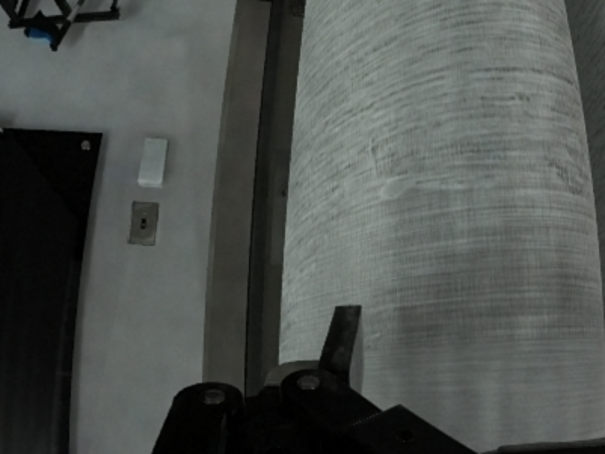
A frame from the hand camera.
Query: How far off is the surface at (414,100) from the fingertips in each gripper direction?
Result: left 1.1 in / up 2.3 in / forward 1.8 in
